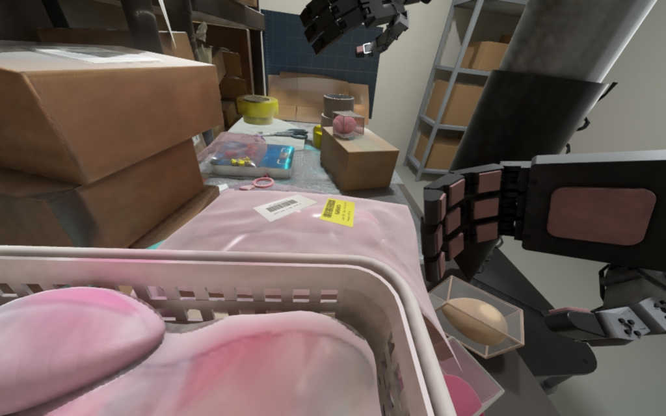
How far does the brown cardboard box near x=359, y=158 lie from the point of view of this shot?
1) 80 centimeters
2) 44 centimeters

2

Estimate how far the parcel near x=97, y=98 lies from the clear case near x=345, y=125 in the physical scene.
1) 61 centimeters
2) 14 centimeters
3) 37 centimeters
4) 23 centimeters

3

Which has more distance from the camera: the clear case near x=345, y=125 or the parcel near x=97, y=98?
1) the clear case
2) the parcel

1

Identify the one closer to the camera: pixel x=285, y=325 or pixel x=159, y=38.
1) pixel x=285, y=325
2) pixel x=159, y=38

1

